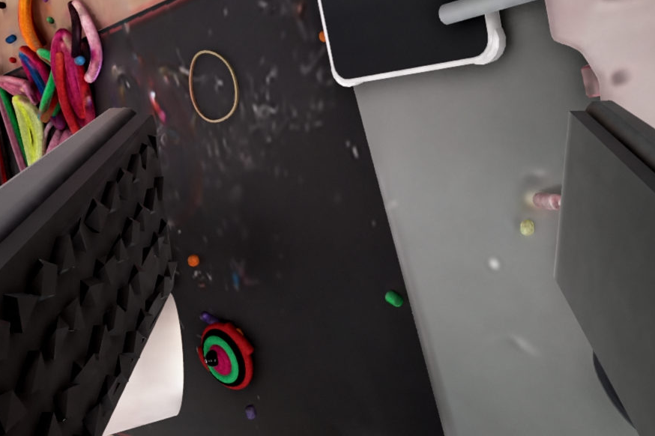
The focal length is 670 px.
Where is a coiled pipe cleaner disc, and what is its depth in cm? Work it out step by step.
Location: (232, 350)
Opposite edges: (204, 330), (250, 379)
Span in the image = √((250 − 204)² + (379 − 330)²) = 67 px
Real span ≈ 4.2 cm
Depth = focal length × real span / span in the image = 670 × 4.2 / 67 = 42.0 cm
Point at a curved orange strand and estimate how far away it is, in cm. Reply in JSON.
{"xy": [32, 41], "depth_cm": 45.2}
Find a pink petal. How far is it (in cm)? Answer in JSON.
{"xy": [19, 88], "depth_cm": 48.5}
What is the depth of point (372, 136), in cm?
29.0
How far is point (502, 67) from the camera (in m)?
0.25
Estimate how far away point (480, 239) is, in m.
0.27
